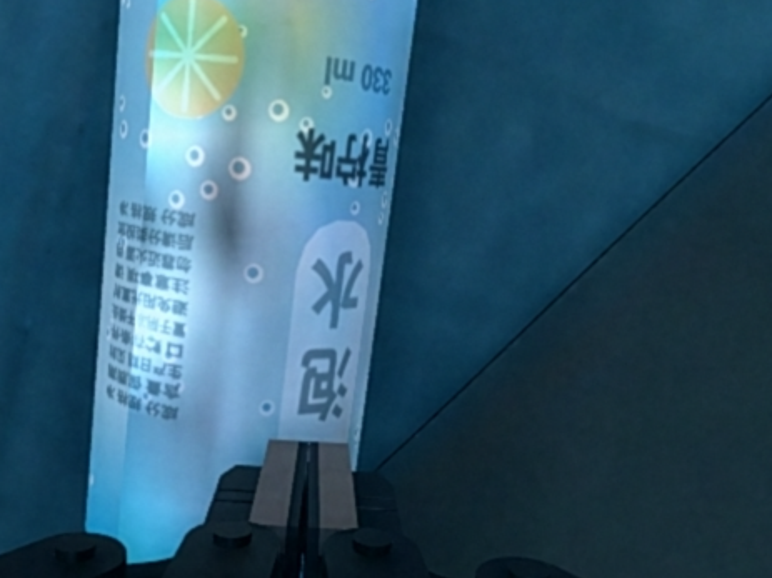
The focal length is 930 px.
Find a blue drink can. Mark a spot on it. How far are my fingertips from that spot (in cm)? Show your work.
Where the fingertips would meet: pixel (304, 510), depth: about 15.3 cm
Blue drink can: pixel (210, 64), depth: about 15.3 cm
Forward = object depth - fingertip depth = 15.3 - 15.3 = 0.0 cm
Right of the fingertips: about -1.5 cm
Down from the fingertips: about -7.4 cm
Total distance = sqrt(forward^2 + right^2 + down^2) = sqrt(0.0^2 + (-1.5)^2 + (-7.4)^2) = 7.6 cm
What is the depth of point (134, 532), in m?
0.174
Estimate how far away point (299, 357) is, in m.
0.165
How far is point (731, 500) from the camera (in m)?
0.222
